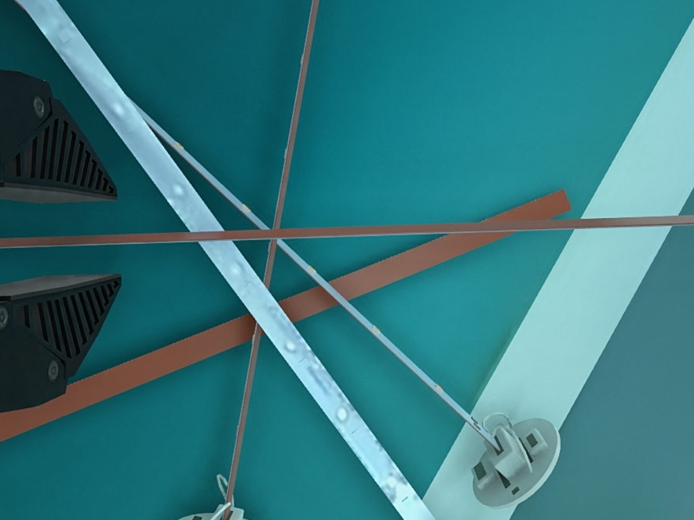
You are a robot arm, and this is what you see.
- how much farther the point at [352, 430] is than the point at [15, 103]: 8.5 cm
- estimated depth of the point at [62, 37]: 18.4 cm
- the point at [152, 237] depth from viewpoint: 19.3 cm
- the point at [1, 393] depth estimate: 12.9 cm
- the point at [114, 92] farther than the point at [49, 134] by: 3.7 cm
